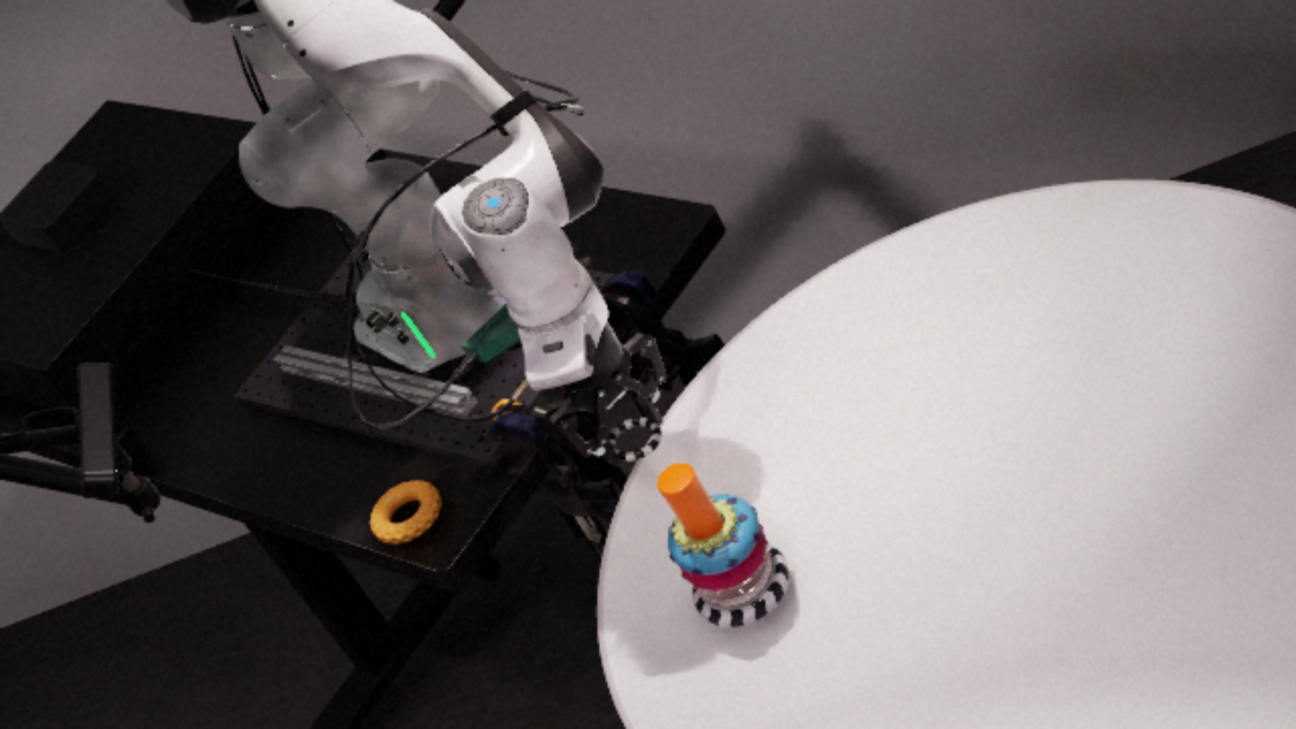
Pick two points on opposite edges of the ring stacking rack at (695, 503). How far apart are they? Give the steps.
Real size ≈ 8.8 cm
Edges: (668, 465), (710, 538)
Size in the image = √((710 - 668)² + (538 - 465)²) = 84 px
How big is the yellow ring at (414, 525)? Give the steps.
Real size ≈ 8.6 cm
Edges: (372, 528), (439, 495)
Size in the image = √((439 - 372)² + (528 - 495)²) = 75 px
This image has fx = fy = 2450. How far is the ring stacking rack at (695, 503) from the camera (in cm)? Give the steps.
Depth = focal length × real size / size in the image = 2450 × 8.8 / 84 = 256.7 cm
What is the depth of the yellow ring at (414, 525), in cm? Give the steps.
Depth = focal length × real size / size in the image = 2450 × 8.6 / 75 = 280.9 cm
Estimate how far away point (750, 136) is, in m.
4.195
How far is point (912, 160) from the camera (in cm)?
426.7
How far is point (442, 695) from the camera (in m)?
4.175
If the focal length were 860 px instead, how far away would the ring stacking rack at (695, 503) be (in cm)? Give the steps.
Depth = focal length × real size / size in the image = 860 × 8.8 / 84 = 90.1 cm
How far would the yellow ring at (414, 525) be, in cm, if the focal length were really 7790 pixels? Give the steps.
Depth = focal length × real size / size in the image = 7790 × 8.6 / 75 = 893.3 cm
